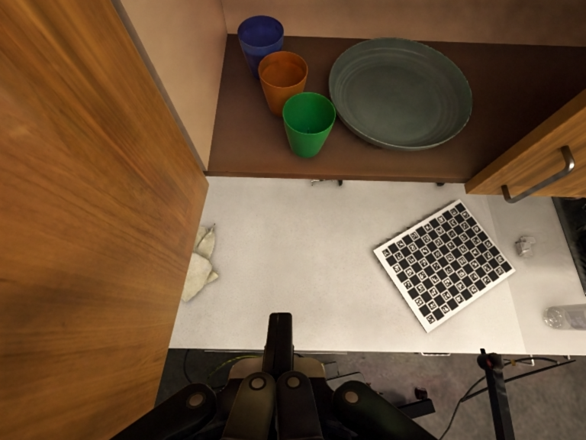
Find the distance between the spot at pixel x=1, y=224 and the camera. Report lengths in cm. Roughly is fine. 14 cm
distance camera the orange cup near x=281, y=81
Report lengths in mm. 488 mm
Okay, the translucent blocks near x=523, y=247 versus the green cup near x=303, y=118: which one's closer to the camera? the green cup
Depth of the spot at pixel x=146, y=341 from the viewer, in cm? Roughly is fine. 31 cm
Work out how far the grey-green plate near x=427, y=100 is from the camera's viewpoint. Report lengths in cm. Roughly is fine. 51 cm
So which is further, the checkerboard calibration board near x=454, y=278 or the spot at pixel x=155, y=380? the checkerboard calibration board near x=454, y=278
